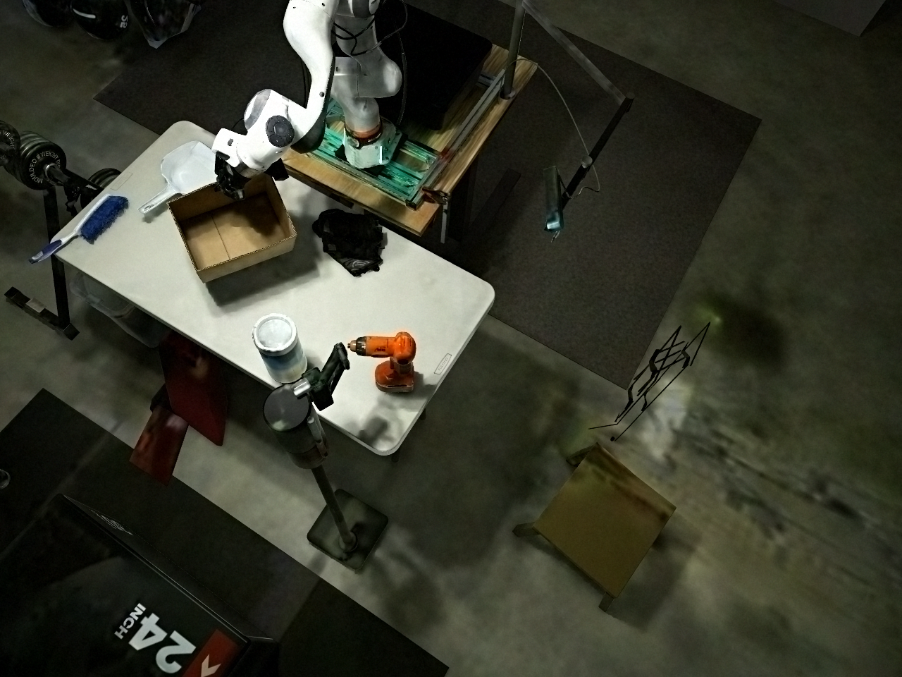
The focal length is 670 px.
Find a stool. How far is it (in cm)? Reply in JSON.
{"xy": [588, 515], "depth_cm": 232.4}
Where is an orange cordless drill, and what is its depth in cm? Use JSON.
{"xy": [398, 363], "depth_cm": 166.0}
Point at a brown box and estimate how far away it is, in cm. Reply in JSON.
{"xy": [219, 252], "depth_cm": 192.2}
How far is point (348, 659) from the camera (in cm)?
232.6
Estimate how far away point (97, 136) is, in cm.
324.7
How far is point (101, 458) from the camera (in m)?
2.573
